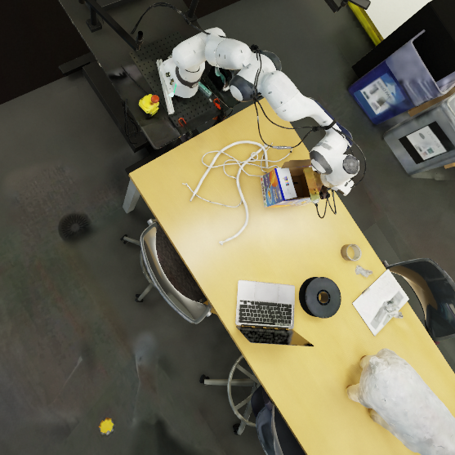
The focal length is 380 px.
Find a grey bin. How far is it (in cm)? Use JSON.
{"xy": [439, 127], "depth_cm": 289.0}
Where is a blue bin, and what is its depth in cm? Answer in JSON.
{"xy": [390, 91], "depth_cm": 311.1}
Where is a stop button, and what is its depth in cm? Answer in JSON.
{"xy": [152, 108], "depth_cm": 185.0}
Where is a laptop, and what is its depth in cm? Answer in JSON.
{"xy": [271, 298], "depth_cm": 188.4}
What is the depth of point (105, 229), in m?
2.722
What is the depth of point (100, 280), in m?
2.644
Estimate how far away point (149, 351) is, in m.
2.631
